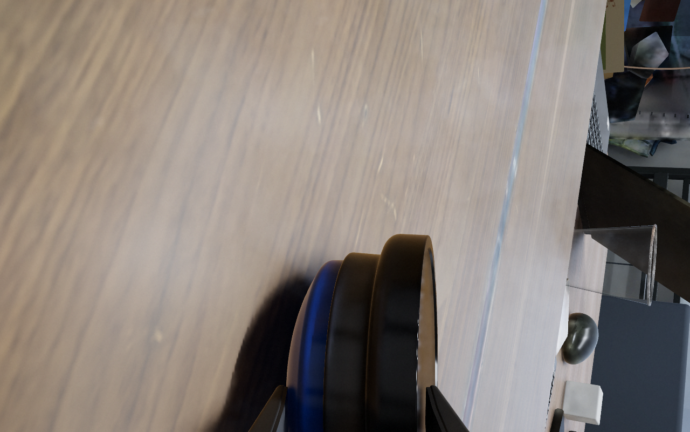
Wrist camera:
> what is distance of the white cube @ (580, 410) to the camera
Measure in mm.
1062 mm.
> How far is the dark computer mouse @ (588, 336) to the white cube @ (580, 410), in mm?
113 mm.
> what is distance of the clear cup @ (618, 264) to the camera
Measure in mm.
781 mm.
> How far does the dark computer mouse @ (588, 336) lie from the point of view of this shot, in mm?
1045 mm.
